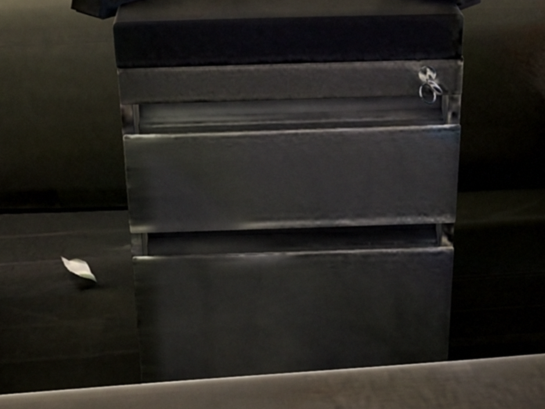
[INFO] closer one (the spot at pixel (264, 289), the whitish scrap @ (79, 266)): the spot at pixel (264, 289)
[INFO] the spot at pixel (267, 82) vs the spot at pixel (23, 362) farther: the spot at pixel (23, 362)
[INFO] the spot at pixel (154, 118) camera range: 1.36 m
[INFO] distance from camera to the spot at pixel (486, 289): 1.96 m
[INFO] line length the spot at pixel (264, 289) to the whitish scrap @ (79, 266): 0.67 m
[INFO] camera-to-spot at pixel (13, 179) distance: 2.23 m
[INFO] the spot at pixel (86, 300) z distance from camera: 1.96 m
